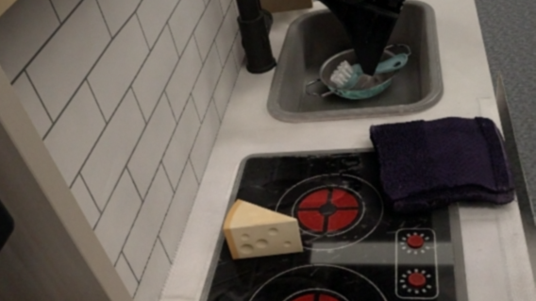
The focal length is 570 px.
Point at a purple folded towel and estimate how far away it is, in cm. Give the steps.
Location: (447, 158)
Endpoints: (379, 170), (509, 157)
Size in the image = sqrt((509 - 379)^2 + (170 - 157)^2) = 131 px
Actual size ≈ 10.3 cm
Distance from the camera = focal length * actual size / size in the image = 570 * 10.3 / 131 = 44.8 cm
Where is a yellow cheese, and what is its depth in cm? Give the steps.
Location: (256, 233)
Endpoints: (223, 230), (298, 222)
Size in the image = sqrt((298 - 223)^2 + (230 - 222)^2) = 75 px
Actual size ≈ 5.8 cm
Distance from the camera = focal length * actual size / size in the image = 570 * 5.8 / 75 = 44.1 cm
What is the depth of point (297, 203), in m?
0.50
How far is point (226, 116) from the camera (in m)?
0.64
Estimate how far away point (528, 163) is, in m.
1.36
